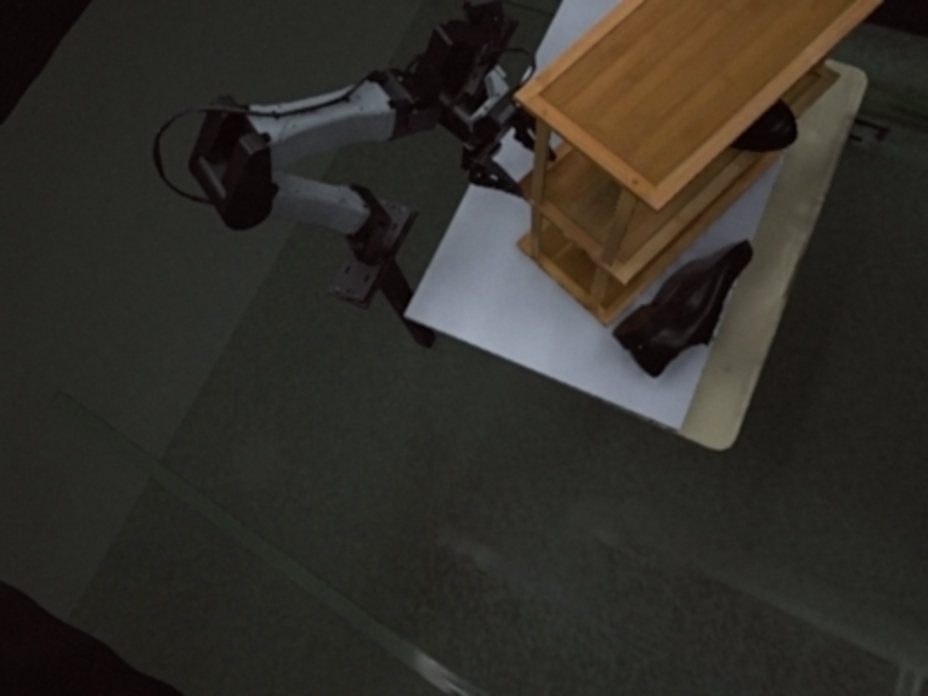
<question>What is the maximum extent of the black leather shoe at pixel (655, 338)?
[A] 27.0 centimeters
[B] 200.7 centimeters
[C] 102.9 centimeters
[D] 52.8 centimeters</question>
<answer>[A] 27.0 centimeters</answer>
